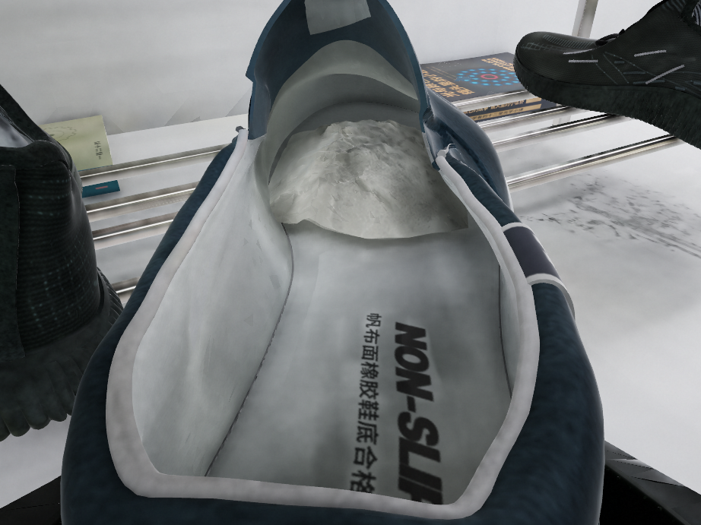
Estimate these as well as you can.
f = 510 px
Between the spot at x=433, y=267 and the spot at x=619, y=279, what's closest to the camera? -> spot at x=433, y=267
How far is the spot at x=239, y=393 away from the spot at x=468, y=48? I need it in mm. -> 820
Let me know the depth of the spot at x=239, y=393. I need it in mm. -> 105
Order the spot at x=347, y=275 and the spot at x=55, y=499 by distance to the camera: which is closest? -> spot at x=55, y=499
What's the distance to the spot at x=474, y=511 from the camera position? I need it in mm. -> 33
how far away is the spot at x=468, y=48 from the camera in this shot
I need it in mm. -> 807
From the spot at x=474, y=511, how far is the spot at x=347, y=275? I need it in mm. -> 113
